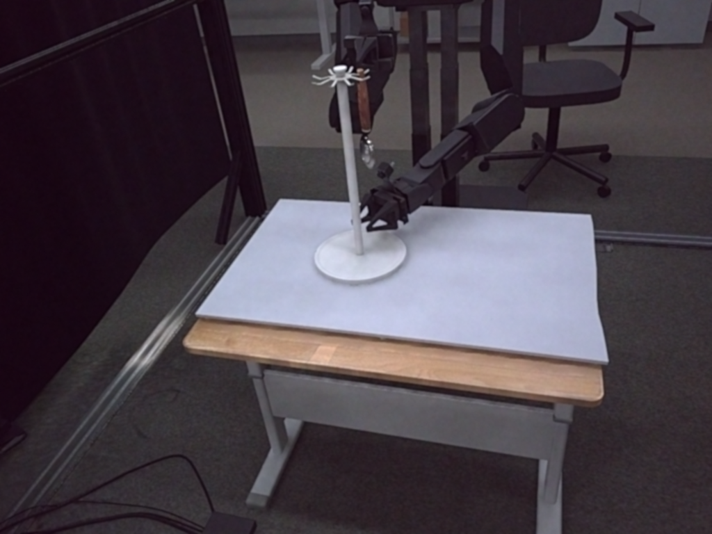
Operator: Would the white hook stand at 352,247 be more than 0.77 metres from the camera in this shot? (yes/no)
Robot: Yes
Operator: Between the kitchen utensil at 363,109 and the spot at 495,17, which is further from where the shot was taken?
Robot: The spot at 495,17
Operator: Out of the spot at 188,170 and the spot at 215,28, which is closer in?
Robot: The spot at 215,28
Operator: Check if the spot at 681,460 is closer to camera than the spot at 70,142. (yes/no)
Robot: Yes
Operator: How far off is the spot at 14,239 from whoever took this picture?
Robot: 1.82 metres
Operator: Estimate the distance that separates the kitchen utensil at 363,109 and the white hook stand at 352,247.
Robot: 0.34 metres
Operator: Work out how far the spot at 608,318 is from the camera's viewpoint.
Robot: 1.99 metres
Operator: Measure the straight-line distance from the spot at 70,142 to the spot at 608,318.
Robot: 1.95 metres
